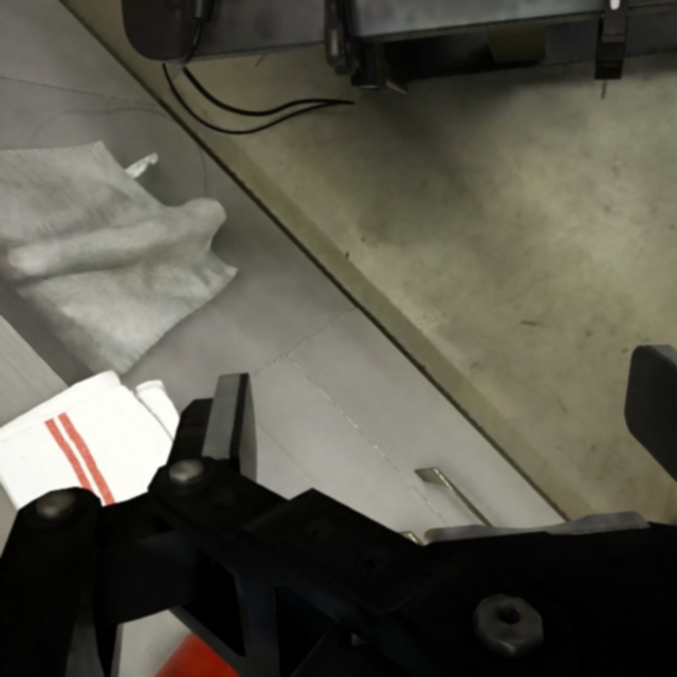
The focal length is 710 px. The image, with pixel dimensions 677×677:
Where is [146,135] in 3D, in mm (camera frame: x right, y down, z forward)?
(-327, -345, 1215)

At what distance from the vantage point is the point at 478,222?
53.84 inches

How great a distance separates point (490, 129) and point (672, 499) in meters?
0.788

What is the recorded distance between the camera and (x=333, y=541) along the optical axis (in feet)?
0.286

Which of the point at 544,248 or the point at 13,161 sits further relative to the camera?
the point at 544,248

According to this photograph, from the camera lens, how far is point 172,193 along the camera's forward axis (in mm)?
1121

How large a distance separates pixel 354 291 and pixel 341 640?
1388mm

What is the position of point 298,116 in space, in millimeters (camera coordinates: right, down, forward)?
(-79, -441, 1421)

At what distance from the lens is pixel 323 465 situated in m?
0.852

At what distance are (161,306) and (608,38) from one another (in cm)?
53.6

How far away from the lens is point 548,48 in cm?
121.3

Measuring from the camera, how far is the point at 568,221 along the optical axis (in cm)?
132.2

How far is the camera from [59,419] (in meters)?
0.588

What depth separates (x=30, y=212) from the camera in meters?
0.759

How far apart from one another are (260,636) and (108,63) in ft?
4.677

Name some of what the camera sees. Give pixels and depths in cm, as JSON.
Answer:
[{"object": "kitchen cabinetry", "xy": [392, 383], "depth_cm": 120.9}]

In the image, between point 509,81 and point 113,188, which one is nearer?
point 113,188

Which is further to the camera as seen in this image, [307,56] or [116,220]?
[307,56]
